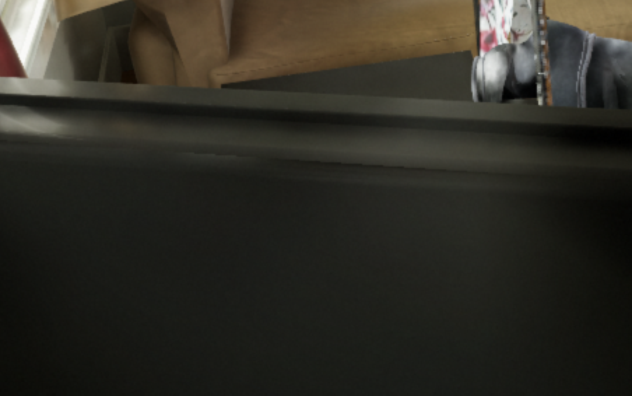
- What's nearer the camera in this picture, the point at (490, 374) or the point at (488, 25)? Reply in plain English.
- Pretty sure it's the point at (490, 374).
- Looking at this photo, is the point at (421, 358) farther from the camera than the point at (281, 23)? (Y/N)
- N
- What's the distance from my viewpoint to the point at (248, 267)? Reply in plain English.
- I'd say 981 millimetres.
